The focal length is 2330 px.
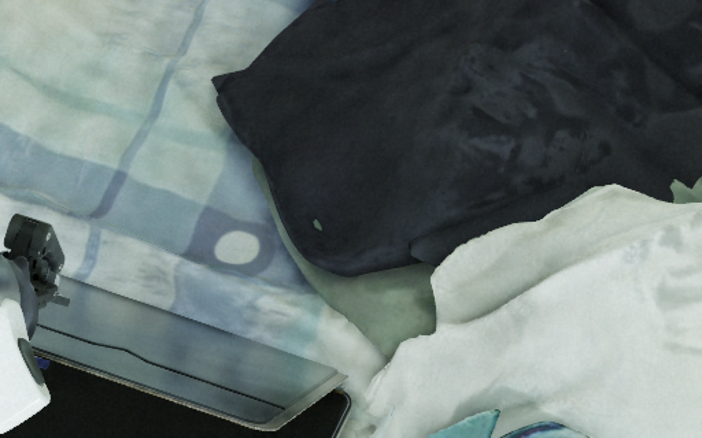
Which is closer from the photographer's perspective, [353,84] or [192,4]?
[353,84]

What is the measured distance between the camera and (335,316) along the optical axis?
1.809m

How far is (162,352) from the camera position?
5.485ft

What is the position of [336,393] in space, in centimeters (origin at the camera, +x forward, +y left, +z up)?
(178.1, 1.1, -13.4)

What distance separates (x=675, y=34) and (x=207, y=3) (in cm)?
41.2

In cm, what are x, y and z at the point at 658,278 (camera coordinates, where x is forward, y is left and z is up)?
(172.7, -22.8, -4.4)

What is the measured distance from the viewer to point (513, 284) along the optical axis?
1.767 meters

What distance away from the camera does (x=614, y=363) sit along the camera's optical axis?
5.644ft

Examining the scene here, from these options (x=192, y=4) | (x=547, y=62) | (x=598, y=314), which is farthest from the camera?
(x=192, y=4)

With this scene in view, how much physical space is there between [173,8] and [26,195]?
0.270 m

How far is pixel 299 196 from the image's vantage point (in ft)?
6.088

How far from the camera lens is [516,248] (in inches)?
69.78

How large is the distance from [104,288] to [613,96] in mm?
437

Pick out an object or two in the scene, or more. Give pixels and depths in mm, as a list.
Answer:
- green cloth (409, 289): 1806 mm

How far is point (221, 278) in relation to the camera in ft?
5.996

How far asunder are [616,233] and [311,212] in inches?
9.84

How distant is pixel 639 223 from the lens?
175.7cm

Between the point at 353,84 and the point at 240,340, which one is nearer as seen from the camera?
the point at 240,340
